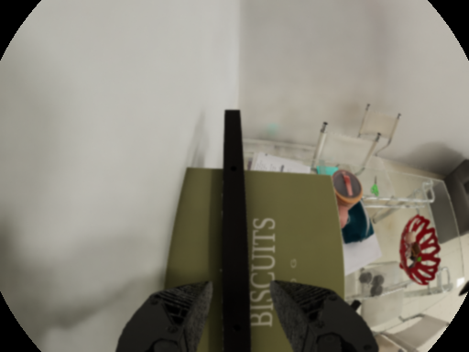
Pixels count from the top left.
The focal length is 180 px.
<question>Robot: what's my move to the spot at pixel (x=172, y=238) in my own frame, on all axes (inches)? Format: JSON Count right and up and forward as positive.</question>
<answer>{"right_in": -2.9, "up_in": 0.9, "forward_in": 2.5}</answer>
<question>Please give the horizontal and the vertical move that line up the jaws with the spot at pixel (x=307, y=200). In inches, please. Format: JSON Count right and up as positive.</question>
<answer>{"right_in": 3.4, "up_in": 2.6}</answer>
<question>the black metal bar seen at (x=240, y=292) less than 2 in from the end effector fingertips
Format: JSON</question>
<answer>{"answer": true}</answer>
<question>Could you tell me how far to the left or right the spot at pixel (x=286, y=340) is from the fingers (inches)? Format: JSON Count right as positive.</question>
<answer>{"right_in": 1.9}</answer>
